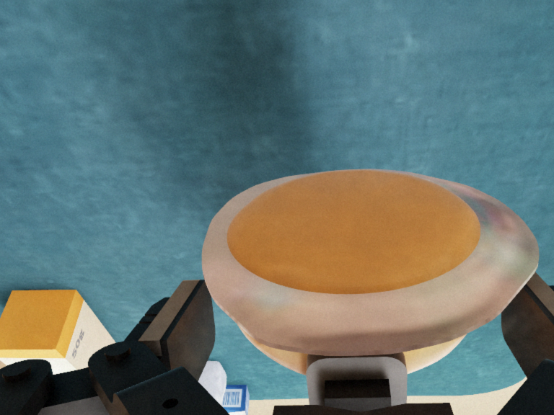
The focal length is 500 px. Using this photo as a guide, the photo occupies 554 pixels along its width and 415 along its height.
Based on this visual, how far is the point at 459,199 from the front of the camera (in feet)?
0.449

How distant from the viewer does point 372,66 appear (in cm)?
31.3

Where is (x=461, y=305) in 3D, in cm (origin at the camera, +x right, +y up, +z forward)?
(3.8, -2.0, 10.2)

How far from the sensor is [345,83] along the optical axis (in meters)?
0.324

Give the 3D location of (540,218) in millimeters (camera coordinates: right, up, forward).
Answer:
(236, -10, 436)

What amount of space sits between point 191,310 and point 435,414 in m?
0.070

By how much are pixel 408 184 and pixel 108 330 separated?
60.9 cm

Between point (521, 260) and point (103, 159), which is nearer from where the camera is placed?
point (521, 260)

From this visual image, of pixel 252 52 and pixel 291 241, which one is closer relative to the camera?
pixel 291 241

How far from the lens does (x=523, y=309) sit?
0.408ft

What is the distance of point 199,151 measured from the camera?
0.384 meters

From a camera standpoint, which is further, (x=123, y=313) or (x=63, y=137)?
(x=123, y=313)

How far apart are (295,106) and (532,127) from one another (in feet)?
0.559

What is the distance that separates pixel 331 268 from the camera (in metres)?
0.111

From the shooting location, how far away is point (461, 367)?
75.5cm

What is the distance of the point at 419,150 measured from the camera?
37.2 centimetres

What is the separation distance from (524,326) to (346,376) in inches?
1.98
